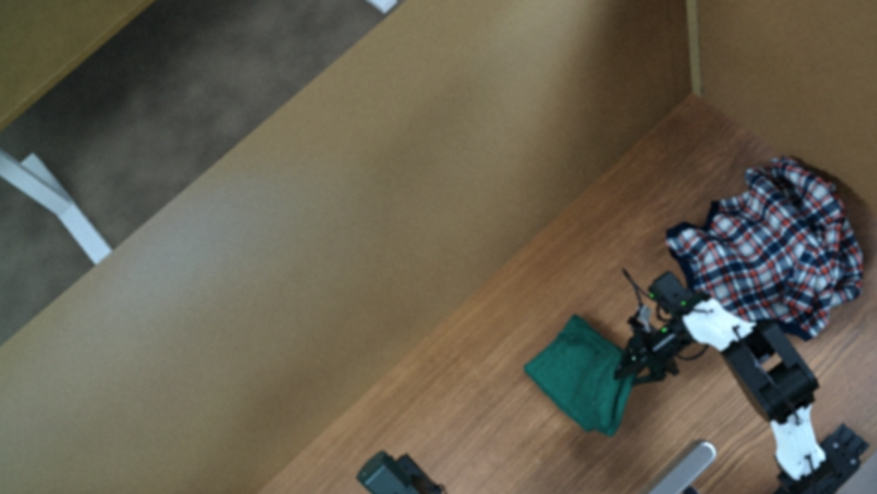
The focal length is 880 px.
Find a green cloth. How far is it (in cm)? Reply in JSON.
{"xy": [600, 401], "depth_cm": 163.8}
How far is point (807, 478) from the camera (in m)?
1.440
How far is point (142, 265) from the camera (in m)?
1.223
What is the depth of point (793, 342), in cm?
171.6
